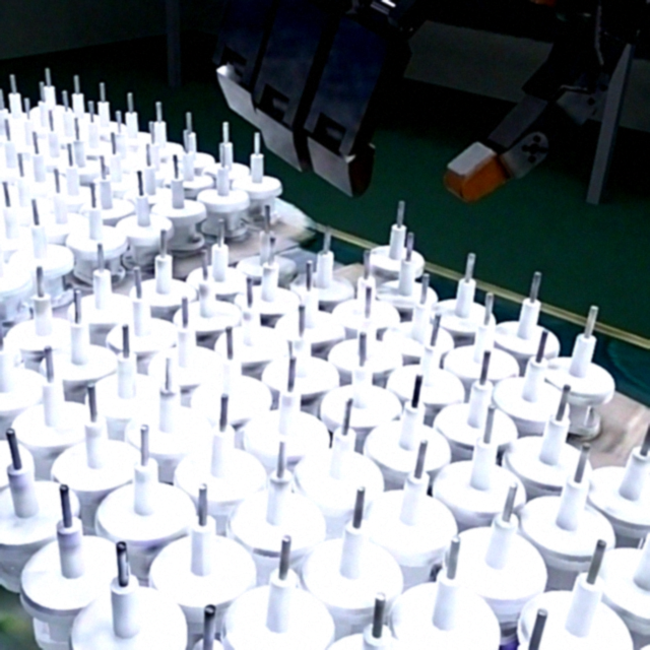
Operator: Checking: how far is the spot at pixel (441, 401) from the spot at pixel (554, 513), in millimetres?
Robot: ~81 mm
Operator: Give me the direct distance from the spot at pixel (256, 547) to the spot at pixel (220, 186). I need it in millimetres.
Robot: ~345 mm
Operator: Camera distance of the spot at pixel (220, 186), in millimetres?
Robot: ~611 mm
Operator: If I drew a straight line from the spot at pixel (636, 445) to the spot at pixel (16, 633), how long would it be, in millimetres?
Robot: ~284 mm
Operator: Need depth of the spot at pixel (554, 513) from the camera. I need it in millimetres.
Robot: ~338 mm
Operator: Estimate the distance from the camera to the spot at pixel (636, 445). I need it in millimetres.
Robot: ~427 mm
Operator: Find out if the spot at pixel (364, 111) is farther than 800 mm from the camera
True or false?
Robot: False
